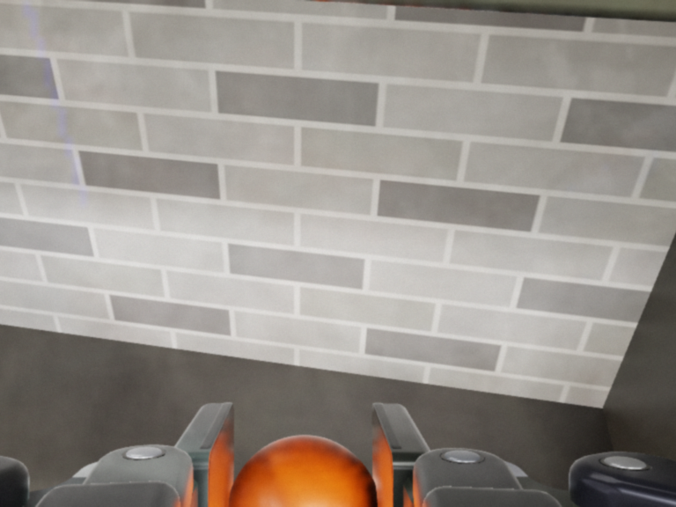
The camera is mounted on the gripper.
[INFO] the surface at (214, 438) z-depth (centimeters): 10
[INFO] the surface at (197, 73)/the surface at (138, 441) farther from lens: surface at (138, 441)
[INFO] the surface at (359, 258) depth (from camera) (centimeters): 20
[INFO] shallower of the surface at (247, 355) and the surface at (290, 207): surface at (290, 207)
